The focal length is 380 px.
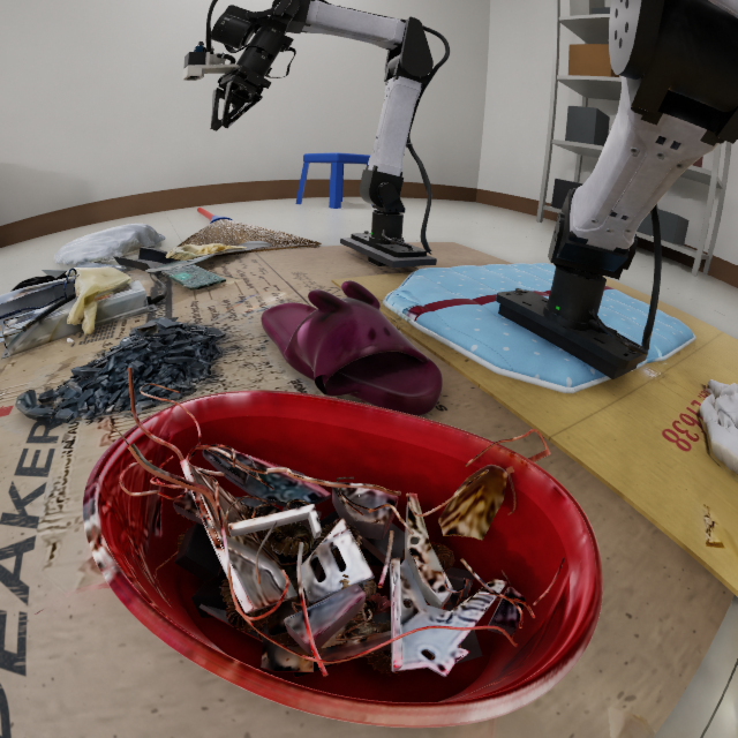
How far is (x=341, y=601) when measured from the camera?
109 millimetres

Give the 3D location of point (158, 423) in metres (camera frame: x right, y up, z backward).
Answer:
(-0.101, -0.026, -0.163)

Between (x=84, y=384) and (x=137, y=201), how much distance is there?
76.12 inches

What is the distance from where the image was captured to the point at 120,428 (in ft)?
0.887

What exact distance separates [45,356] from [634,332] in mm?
804

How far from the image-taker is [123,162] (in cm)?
154.2

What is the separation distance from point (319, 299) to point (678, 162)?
297 mm

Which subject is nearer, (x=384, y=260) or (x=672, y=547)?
(x=672, y=547)

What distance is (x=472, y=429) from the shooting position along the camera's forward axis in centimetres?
30.2

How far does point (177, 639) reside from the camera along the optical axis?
0.079 metres

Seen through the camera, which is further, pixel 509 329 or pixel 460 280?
pixel 460 280

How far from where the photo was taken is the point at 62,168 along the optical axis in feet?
4.456

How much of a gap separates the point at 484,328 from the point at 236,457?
1.100 ft

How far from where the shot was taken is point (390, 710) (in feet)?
0.223

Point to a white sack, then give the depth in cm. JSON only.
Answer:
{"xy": [133, 239], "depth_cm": 83.1}

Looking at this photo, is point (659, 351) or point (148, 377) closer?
point (148, 377)

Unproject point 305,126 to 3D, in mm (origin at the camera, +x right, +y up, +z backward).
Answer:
(-387, 1470, -1984)

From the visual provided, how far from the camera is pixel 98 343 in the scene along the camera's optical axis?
39.9 centimetres

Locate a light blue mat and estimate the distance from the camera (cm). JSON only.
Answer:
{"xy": [441, 307], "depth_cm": 48.0}
